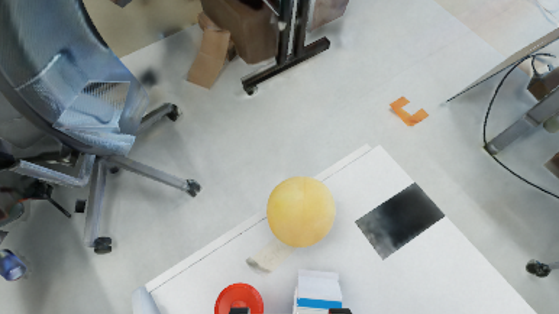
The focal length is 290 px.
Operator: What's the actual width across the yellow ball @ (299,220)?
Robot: 6 centimeters
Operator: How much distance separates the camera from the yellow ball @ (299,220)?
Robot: 25 centimeters
